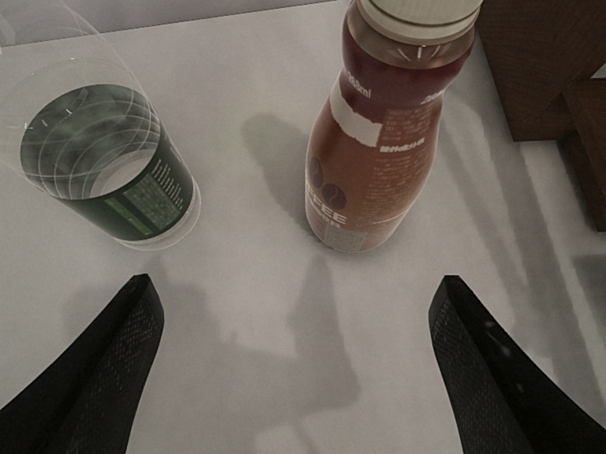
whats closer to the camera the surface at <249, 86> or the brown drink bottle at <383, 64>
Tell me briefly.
The brown drink bottle at <383, 64>.
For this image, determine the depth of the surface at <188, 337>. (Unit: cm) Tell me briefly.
Roughly 20.6 centimeters from the viewpoint.
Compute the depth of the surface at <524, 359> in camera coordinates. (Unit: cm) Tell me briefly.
That's 8.5 centimeters.
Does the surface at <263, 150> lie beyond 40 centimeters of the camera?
No
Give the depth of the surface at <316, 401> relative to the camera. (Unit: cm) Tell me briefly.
I'd estimate 19.4 centimeters.
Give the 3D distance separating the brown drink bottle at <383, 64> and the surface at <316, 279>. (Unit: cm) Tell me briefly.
That's roughly 14.3 centimeters.
